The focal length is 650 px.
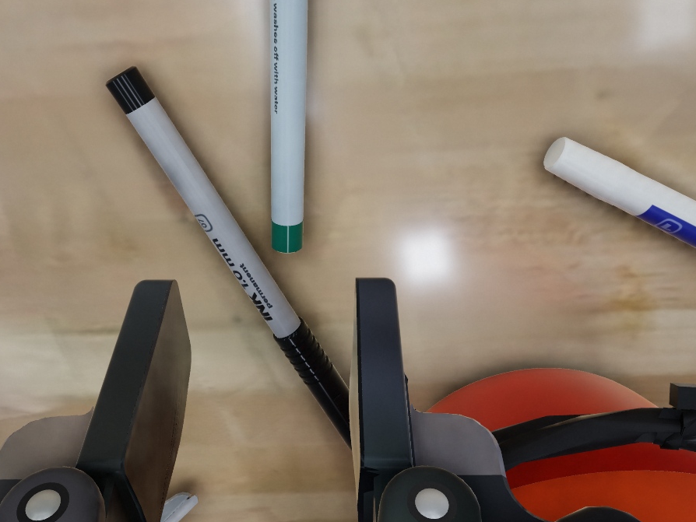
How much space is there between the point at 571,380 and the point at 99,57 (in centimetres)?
16.6

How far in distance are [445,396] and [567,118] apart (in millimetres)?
102

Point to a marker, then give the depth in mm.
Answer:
(286,237), 185 mm

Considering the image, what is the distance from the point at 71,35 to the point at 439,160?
104mm

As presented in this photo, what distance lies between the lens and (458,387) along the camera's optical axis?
22.4cm

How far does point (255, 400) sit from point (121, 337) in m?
0.13

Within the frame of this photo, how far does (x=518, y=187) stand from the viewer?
0.19 metres

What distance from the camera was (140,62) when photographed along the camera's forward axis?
169 mm

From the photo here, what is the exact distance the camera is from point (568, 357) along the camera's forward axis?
0.716 ft

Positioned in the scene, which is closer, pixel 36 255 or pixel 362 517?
pixel 362 517

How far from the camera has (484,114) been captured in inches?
6.98

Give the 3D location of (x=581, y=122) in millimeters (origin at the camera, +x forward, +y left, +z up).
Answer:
(179, -64, 38)

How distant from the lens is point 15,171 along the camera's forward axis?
0.604ft

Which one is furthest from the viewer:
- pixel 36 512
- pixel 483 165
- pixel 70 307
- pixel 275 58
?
pixel 70 307

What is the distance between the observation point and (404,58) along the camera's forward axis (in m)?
0.17

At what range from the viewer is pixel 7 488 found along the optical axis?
0.08 m

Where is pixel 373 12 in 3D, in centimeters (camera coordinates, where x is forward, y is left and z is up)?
(16.4, -0.6, 6.3)

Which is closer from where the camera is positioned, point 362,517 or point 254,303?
point 362,517
